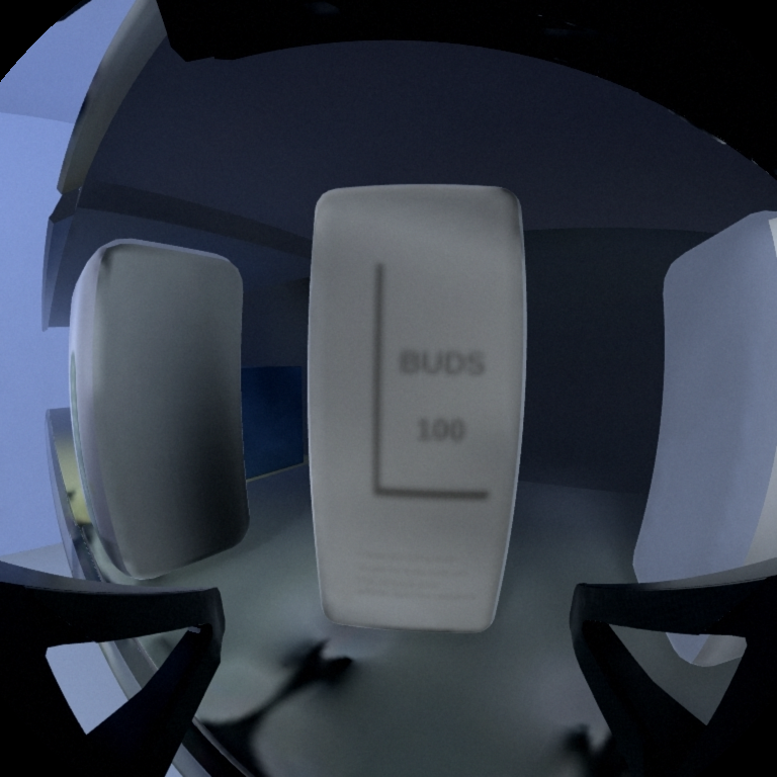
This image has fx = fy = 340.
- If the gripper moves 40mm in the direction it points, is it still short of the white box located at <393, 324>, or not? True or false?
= False.
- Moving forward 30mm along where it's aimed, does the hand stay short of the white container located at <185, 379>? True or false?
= True.
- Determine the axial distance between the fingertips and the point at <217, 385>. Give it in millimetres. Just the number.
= 66
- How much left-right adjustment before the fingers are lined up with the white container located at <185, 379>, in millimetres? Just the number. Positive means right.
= -90
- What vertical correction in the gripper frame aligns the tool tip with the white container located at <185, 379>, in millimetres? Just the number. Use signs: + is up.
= 70
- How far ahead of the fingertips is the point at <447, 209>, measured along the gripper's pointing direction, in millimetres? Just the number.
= 12
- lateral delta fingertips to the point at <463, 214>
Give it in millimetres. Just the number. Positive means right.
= 22
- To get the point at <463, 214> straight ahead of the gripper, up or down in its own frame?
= up
